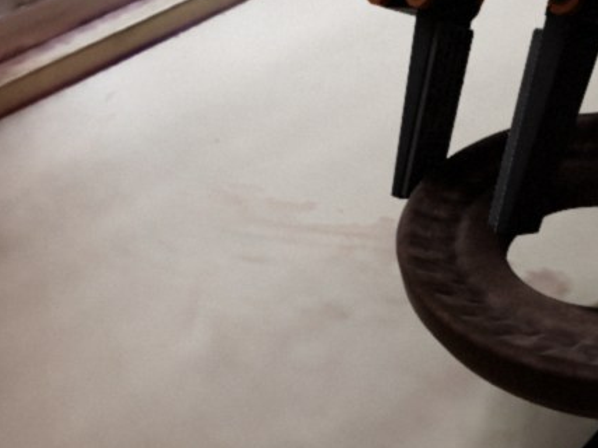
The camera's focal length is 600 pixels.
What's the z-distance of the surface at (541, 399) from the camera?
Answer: 6.1 inches
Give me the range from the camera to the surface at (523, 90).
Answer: 7.2 inches
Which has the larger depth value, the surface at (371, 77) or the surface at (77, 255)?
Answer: the surface at (371, 77)
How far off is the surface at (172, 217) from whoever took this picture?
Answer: 15.3 inches
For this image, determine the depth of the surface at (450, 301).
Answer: 6.8 inches
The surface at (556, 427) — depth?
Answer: 8.1 inches
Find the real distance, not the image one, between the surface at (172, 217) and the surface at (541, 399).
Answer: 11.0 inches
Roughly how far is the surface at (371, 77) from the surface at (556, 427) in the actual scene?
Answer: 12.9 inches
